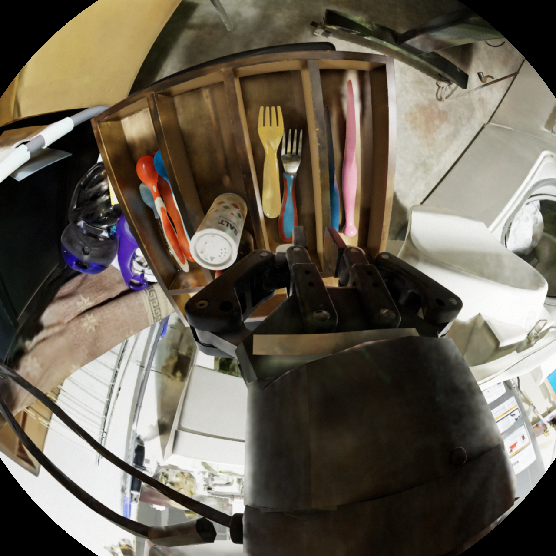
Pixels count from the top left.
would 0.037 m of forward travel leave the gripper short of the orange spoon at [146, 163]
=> yep
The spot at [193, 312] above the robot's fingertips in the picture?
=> nope
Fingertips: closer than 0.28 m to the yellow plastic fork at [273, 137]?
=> yep
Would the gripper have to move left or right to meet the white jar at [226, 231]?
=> left
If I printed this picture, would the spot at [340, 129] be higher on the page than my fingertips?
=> yep
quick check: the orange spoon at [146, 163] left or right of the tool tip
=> left
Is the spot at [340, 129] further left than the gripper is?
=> nope
